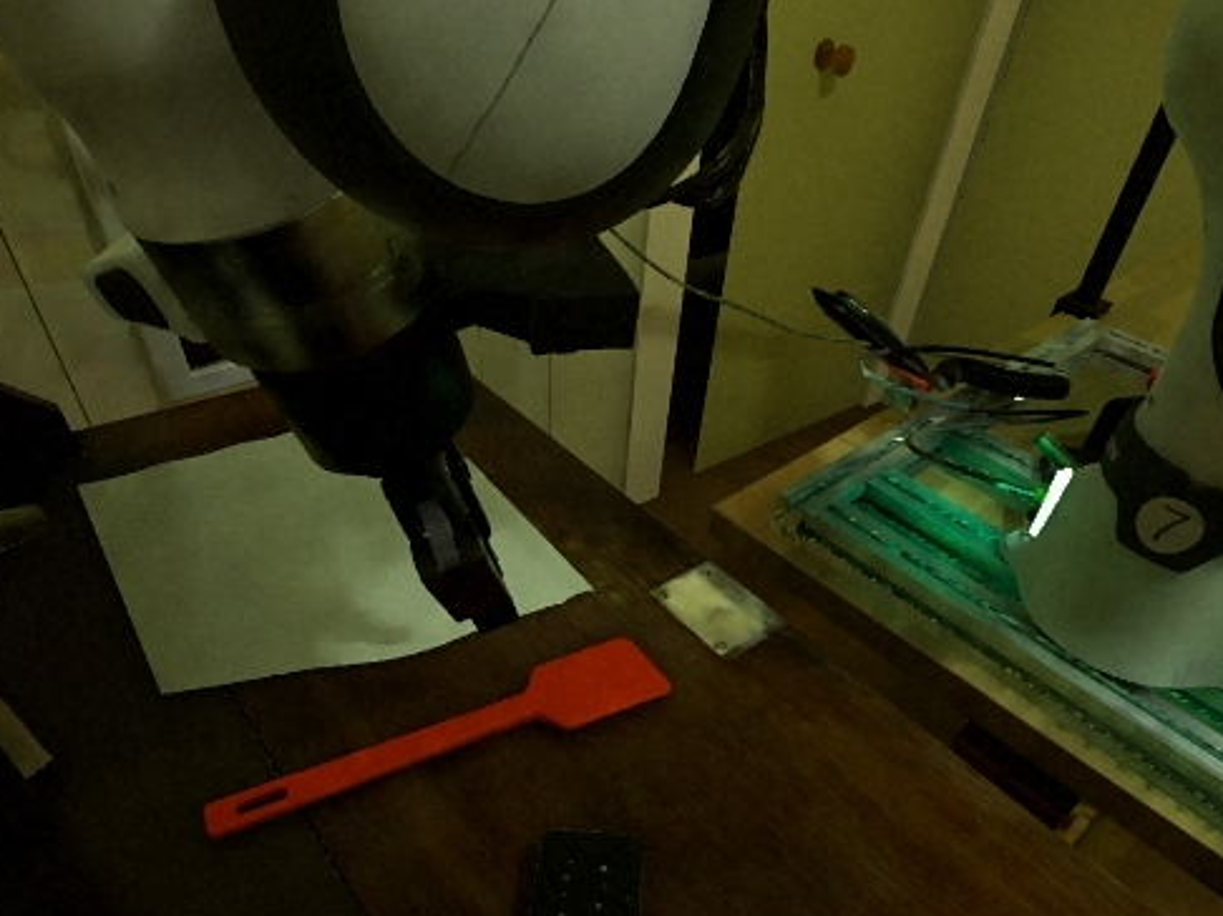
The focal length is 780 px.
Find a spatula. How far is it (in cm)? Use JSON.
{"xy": [559, 695], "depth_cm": 48.8}
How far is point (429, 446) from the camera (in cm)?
30.6
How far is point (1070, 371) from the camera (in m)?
0.923
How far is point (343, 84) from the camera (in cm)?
13.5
